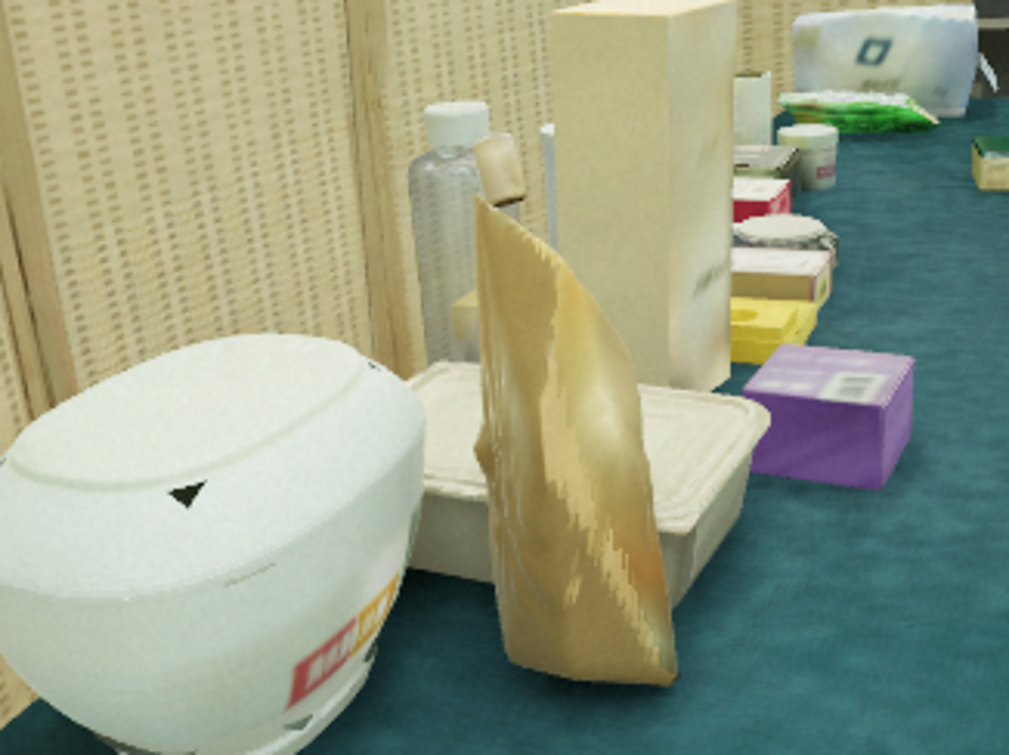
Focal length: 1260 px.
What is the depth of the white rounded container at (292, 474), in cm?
42.0
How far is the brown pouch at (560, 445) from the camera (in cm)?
44.8
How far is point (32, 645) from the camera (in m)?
0.39
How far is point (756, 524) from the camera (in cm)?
57.9
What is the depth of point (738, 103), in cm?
115.9
